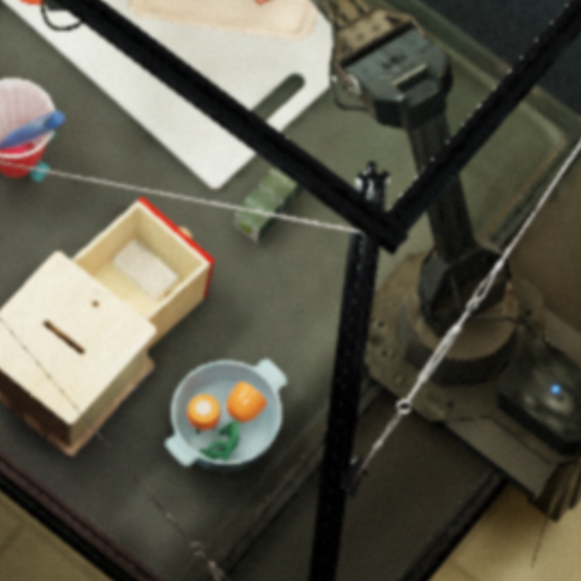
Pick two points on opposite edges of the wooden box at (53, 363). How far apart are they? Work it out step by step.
Real size ≈ 18.3 cm
Opposite edges: (11, 411), (116, 295)
Apparent size = √((116 - 11)² + (411 - 295)²) = 156 px
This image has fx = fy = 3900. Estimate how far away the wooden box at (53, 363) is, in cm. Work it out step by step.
Distance from the camera = focal length × real size / apparent size = 3900 × 18.3 / 156 = 457.5 cm
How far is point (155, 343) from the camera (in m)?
4.407
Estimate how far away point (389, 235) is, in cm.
307.4
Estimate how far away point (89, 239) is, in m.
4.465
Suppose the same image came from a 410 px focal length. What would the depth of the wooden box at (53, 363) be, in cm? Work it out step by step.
Distance from the camera = focal length × real size / apparent size = 410 × 18.3 / 156 = 48.1 cm
